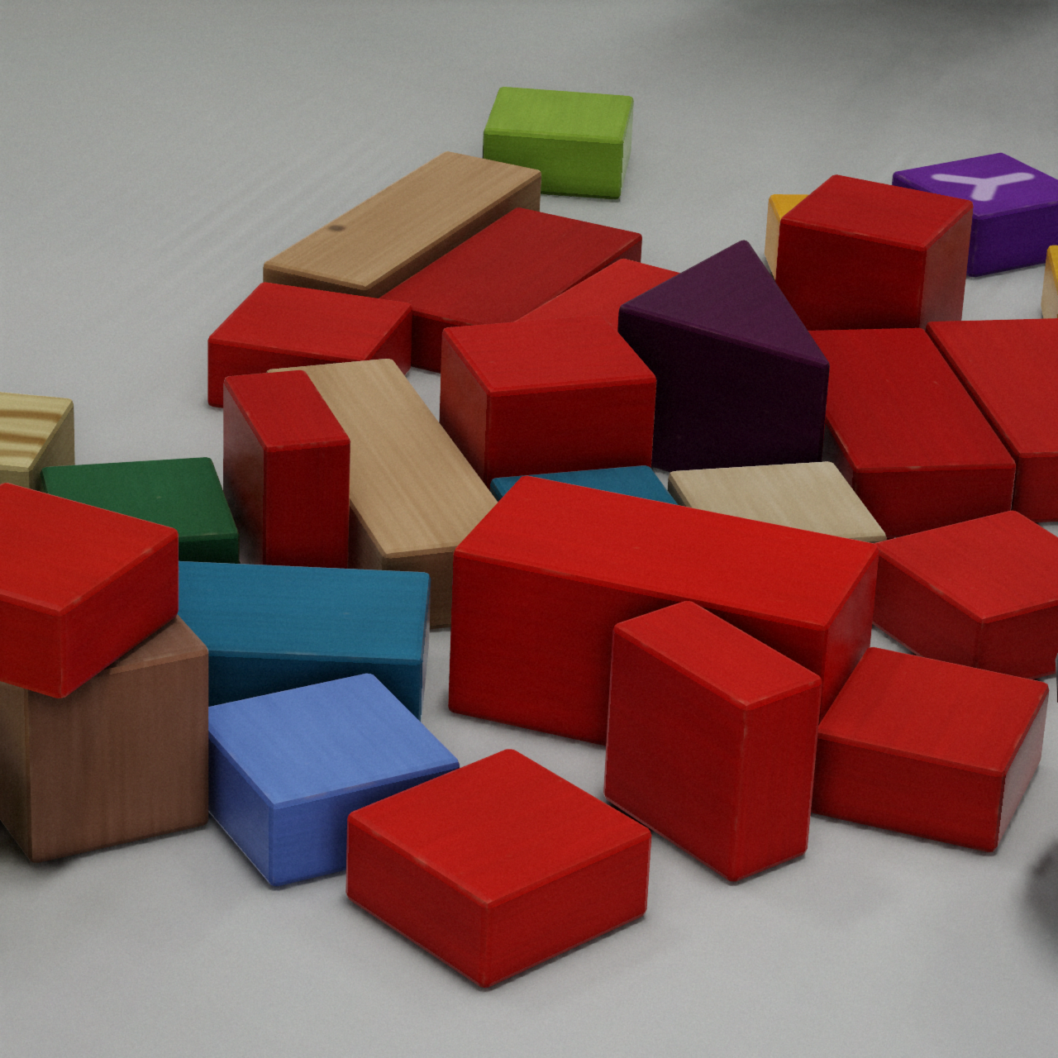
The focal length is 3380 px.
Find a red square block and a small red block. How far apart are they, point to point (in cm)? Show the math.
Red square block: pixel (553, 874), depth ≈ 44.8 cm
Small red block: pixel (722, 751), depth ≈ 46.7 cm
Gap across the image ≈ 2.8 cm
Depth gap = 46.7 − 44.8 = 1.9 cm
Distance = √(gap across the image² + depth gap²) = √(2.8² + 1.9²) = 3.4 cm
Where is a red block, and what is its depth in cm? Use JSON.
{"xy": [903, 750], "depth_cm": 48.2}
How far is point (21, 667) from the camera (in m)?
0.454
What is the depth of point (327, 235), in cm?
65.2
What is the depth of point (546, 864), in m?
0.450
